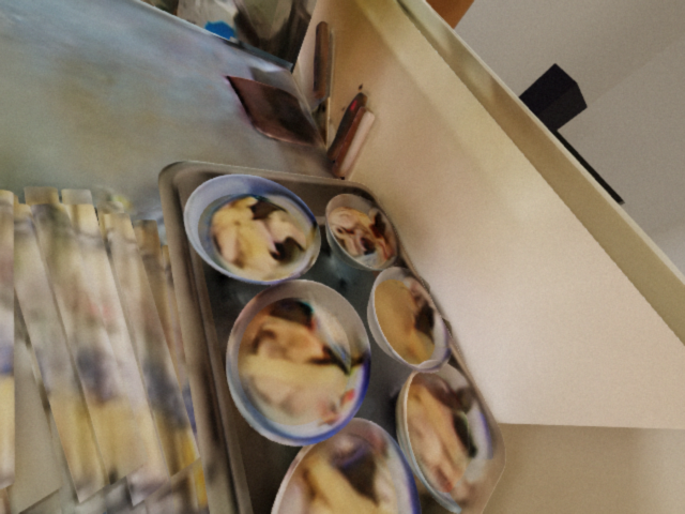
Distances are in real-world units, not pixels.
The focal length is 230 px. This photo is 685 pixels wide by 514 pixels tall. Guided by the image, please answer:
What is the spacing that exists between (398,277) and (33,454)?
1.093 ft

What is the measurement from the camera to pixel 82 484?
13.5cm

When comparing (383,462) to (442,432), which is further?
(442,432)

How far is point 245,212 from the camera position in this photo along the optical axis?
0.250 metres

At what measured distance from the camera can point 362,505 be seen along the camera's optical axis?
0.569 feet

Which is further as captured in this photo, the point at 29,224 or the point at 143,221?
the point at 143,221

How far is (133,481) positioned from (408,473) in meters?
0.198

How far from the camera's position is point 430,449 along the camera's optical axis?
22.7 cm

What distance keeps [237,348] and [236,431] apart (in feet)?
0.235

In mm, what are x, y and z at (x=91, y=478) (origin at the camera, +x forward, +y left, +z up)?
(138, 149, -131)

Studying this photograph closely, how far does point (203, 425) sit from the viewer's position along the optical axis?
0.142m

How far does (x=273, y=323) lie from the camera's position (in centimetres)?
20.1

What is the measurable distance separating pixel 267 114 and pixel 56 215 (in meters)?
0.336

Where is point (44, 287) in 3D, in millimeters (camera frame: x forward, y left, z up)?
(166, 212, -22)

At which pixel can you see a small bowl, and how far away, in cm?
(270,243), 24.6 cm

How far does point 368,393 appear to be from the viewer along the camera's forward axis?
26.5cm

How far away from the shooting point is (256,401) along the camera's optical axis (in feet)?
0.571

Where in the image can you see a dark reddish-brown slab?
(283, 118)

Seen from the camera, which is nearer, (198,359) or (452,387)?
(198,359)
